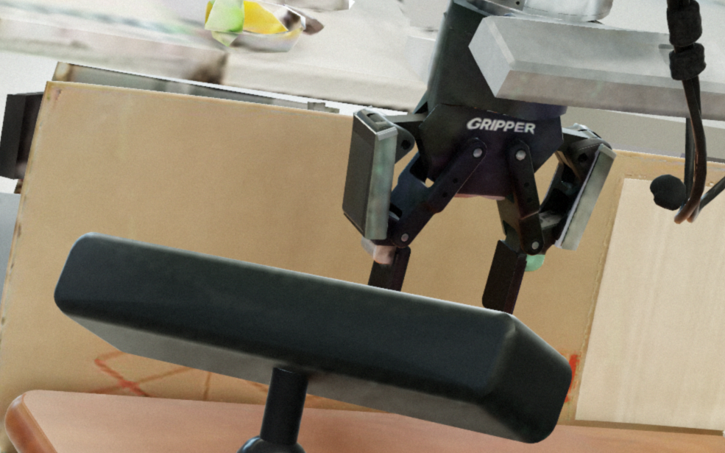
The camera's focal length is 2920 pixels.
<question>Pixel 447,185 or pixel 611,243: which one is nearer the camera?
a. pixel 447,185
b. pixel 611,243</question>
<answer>a</answer>
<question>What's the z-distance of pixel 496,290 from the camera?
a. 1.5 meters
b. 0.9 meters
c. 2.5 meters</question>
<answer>a</answer>
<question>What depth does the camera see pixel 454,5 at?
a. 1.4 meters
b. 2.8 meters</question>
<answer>a</answer>
